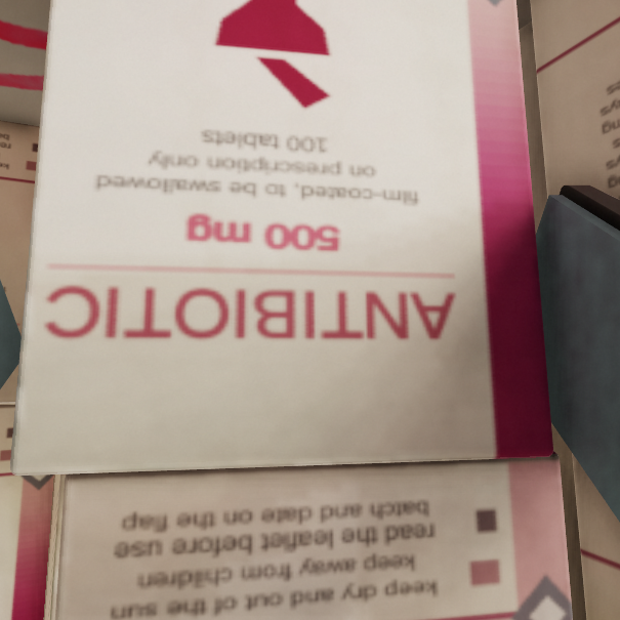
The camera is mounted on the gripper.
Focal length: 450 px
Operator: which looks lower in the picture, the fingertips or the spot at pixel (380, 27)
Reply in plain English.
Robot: In the picture, the fingertips appear lower than the spot at pixel (380, 27).
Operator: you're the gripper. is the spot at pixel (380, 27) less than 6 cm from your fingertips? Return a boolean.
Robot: true
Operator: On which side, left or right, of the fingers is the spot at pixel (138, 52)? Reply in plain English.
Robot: I'm going with left.
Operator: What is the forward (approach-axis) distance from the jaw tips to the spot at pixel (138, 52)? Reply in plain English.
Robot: 0.8 cm in the pointing direction.
